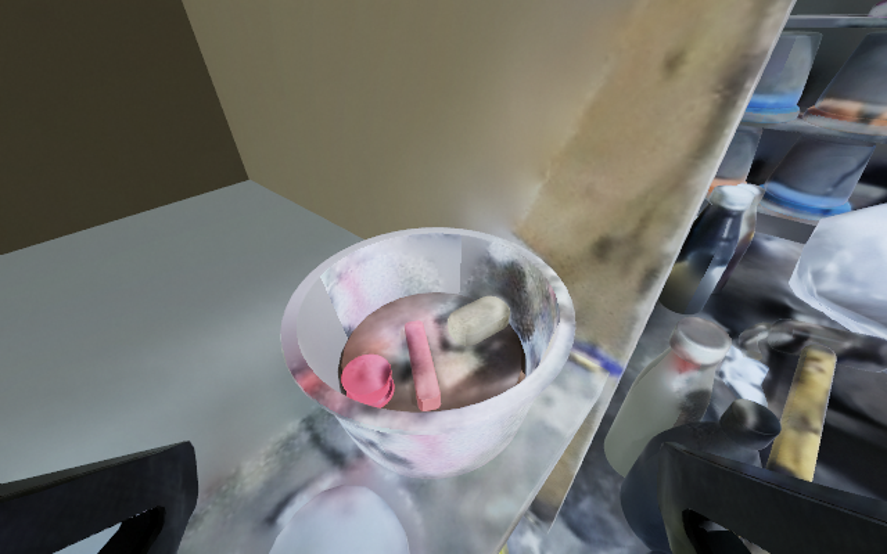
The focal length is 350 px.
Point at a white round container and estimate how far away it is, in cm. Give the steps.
Pixel: (322, 315)
Edge pixels: (345, 248), (520, 424)
Span in pixels = sqrt((520 - 345)**2 + (424 - 248)**2) = 248 px
True span ~ 9.1 cm
Depth = focal length * true span / span in pixels = 350 * 9.1 / 248 = 12.8 cm
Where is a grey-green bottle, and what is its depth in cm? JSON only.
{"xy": [688, 364], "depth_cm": 22.8}
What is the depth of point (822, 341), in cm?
38.3
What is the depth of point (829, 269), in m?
0.40
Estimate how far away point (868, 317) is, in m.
0.38
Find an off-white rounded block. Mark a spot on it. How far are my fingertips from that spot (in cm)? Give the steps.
Where the fingertips would meet: pixel (422, 474), depth ~ 7.1 cm
Off-white rounded block: pixel (488, 312), depth ~ 14.0 cm
Forward = object depth - fingertip depth = 14.0 - 7.1 = 6.9 cm
Right of the fingertips ~ 2.2 cm
Down from the fingertips ~ -2.6 cm
Distance = sqrt(forward**2 + right**2 + down**2) = sqrt(6.9**2 + 2.2**2 + (-2.6)**2) = 7.7 cm
